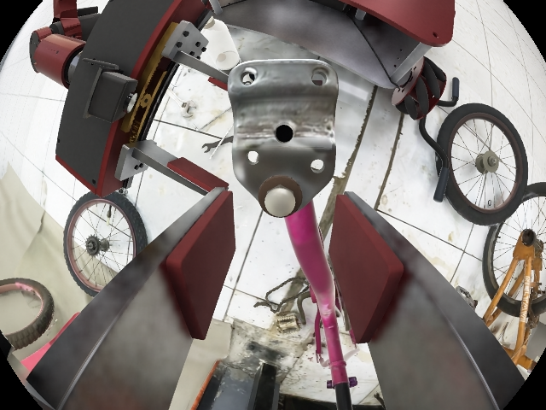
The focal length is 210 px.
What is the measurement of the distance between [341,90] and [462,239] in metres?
0.643

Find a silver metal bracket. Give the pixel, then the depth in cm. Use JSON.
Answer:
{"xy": [275, 97], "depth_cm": 9.0}

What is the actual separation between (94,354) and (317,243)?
0.231 metres

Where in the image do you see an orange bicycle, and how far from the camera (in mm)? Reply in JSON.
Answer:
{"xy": [491, 282], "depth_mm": 400}

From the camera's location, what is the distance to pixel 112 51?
0.086 m

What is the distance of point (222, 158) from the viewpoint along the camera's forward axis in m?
0.565

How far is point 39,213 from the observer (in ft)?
2.193

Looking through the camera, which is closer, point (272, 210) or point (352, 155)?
point (272, 210)

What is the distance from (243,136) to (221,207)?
56mm

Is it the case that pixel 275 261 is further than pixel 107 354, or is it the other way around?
pixel 275 261

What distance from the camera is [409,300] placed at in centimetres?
2.7

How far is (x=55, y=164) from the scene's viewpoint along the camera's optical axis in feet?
2.078

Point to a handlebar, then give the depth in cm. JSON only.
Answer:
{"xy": [439, 194], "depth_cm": 45.2}

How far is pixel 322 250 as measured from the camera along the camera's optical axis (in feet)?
0.789

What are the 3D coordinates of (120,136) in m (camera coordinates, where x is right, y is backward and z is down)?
(-0.105, -0.114, -0.047)

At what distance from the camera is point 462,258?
524 mm

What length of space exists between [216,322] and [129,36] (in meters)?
0.725

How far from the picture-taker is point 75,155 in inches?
4.40

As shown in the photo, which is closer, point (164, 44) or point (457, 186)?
point (164, 44)

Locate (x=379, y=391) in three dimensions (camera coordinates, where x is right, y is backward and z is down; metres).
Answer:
(0.465, -0.588, 0.816)
